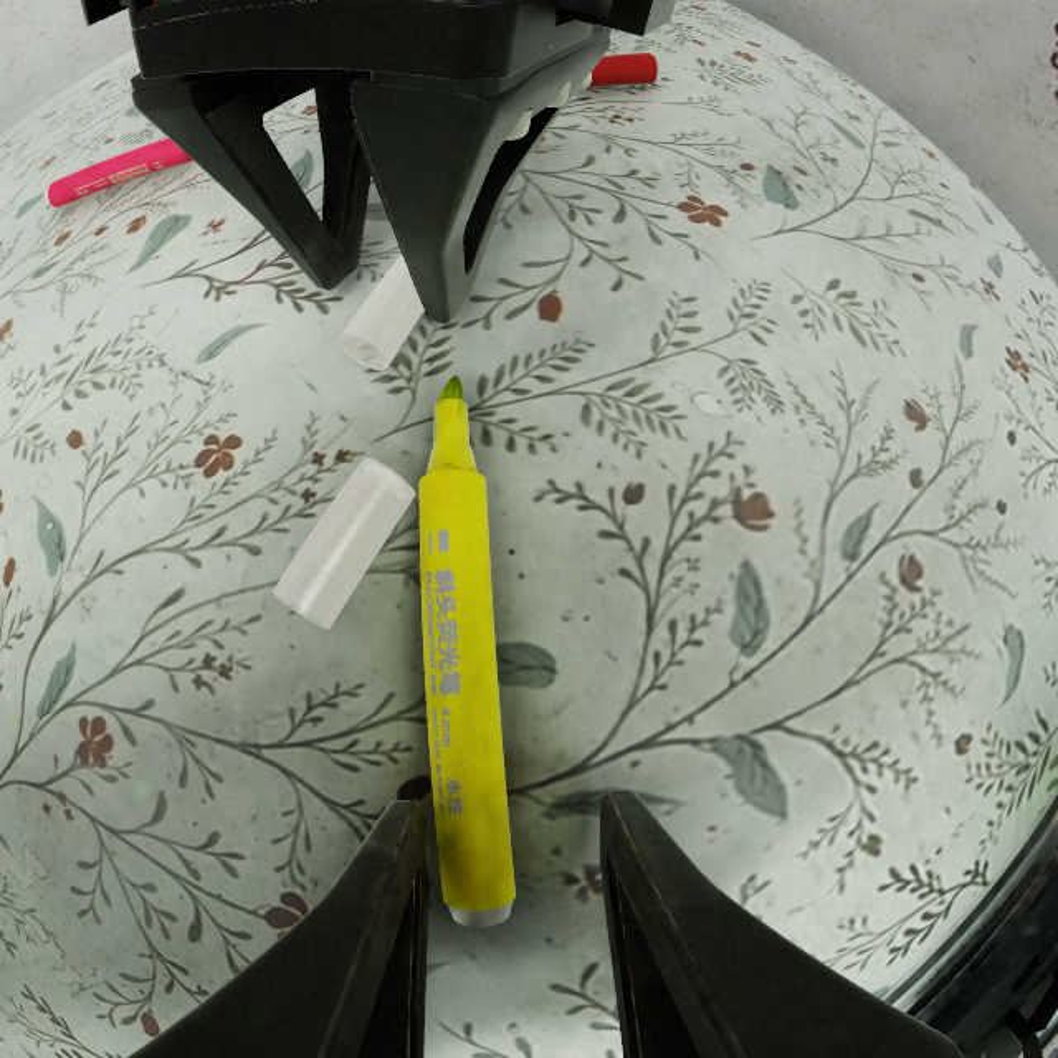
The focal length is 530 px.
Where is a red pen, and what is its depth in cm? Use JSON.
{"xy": [141, 159], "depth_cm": 15.2}
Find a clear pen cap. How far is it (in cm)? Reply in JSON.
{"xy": [359, 536], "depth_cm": 10.7}
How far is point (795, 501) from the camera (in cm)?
13.1
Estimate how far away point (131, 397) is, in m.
0.130
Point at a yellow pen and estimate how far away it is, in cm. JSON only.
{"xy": [457, 809], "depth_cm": 9.1}
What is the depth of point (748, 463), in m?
0.133
